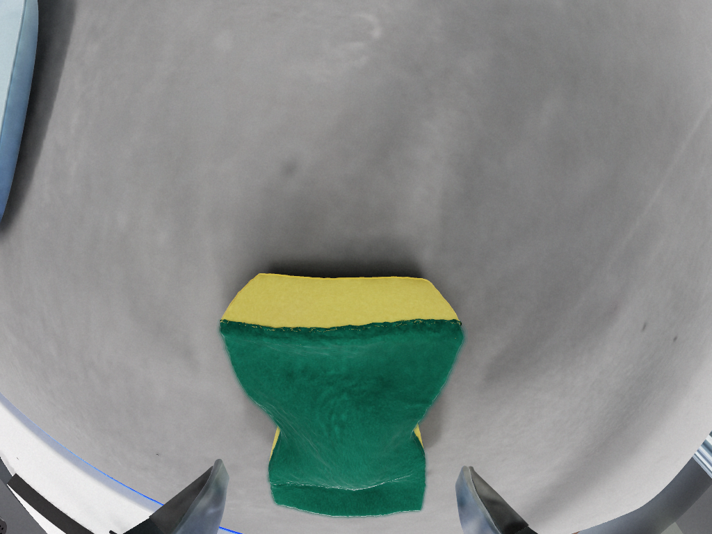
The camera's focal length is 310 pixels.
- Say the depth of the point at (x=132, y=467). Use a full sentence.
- The point at (x=132, y=467) has a depth from the camera of 148 millimeters.
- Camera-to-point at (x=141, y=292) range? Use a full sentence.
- Seen from the camera, the point at (x=141, y=292) lies at a depth of 108 millimeters.
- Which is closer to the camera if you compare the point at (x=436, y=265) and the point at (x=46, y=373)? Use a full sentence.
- In this photo, of the point at (x=436, y=265) and the point at (x=46, y=373), the one closer to the camera is the point at (x=436, y=265).
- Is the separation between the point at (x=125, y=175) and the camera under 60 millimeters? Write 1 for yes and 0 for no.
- 0
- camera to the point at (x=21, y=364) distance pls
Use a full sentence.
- The point at (x=21, y=364) sits 125 millimeters from the camera.
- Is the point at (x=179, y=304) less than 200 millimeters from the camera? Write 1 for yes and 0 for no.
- 1
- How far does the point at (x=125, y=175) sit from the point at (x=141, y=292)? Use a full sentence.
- Between the point at (x=141, y=292) and the point at (x=125, y=175), the distance is 48 millimeters.
